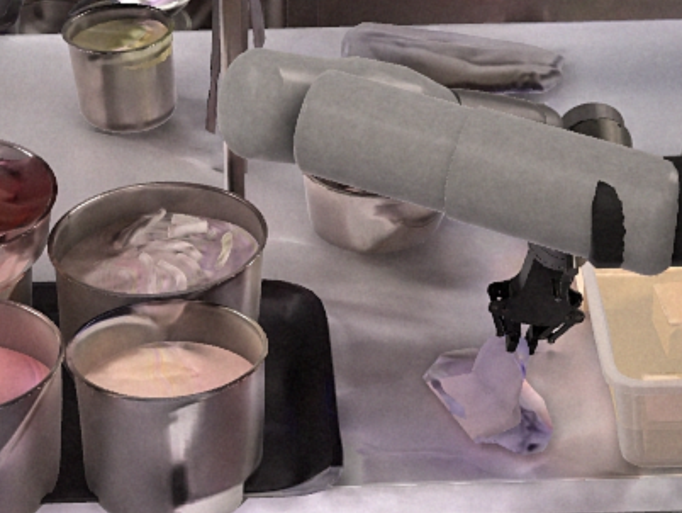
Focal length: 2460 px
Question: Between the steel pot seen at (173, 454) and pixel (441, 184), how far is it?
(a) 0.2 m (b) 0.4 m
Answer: b

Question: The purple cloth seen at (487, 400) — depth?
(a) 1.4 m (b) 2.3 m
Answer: b

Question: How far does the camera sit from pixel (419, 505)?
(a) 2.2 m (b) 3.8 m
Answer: a

